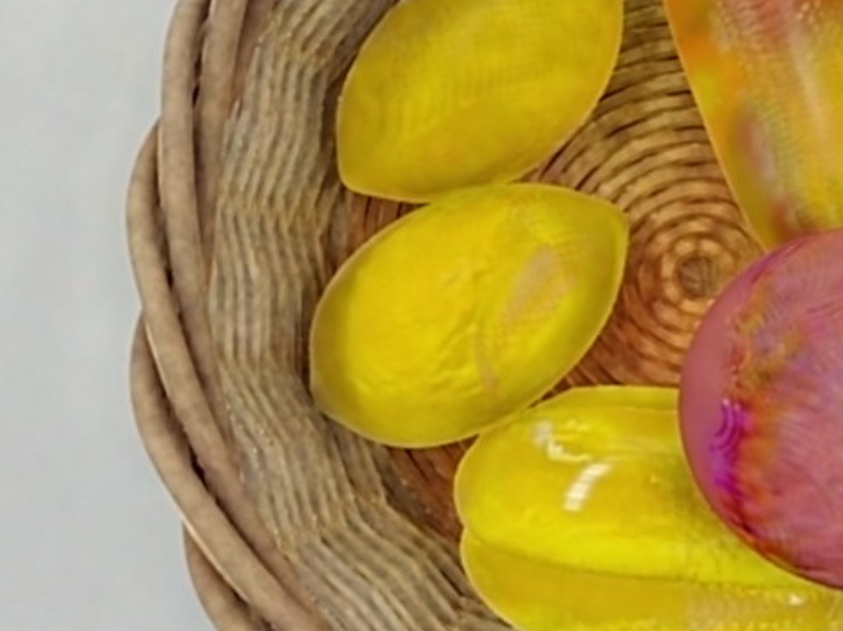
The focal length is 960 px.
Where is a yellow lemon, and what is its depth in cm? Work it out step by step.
Location: (510, 59)
Opposite edges: (349, 70), (611, 70)
Size in pixels = 611 - 349 = 262 px
Physical size ≈ 5.8 cm
Distance from the camera = focal length · physical size / size in pixels = 960 · 5.8 / 262 = 21.3 cm
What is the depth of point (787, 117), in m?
0.183
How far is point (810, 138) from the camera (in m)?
0.181
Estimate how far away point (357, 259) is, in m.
0.206
